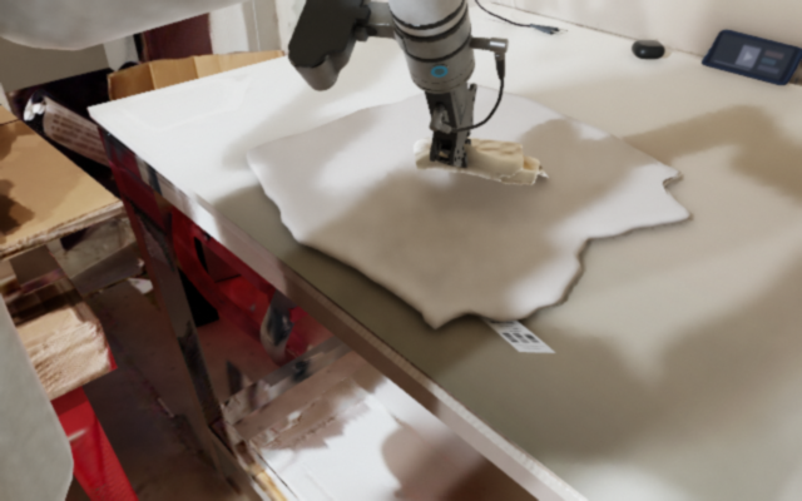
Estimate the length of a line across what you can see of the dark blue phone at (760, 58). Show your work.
Actual span ≈ 14.3 cm
Opposite edges: (710, 46), (796, 68)
Span in the image = sqrt((796 - 710)^2 + (68 - 46)^2) = 89 px
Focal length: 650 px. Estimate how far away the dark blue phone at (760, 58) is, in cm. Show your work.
Distance from the camera = focal length * actual span / span in the image = 650 * 14.3 / 89 = 104.4 cm
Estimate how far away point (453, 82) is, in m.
0.526
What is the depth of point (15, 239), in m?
0.705
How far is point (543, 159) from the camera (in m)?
0.825
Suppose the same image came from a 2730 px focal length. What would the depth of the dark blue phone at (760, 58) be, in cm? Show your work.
Distance from the camera = focal length * actual span / span in the image = 2730 * 14.3 / 89 = 438.6 cm
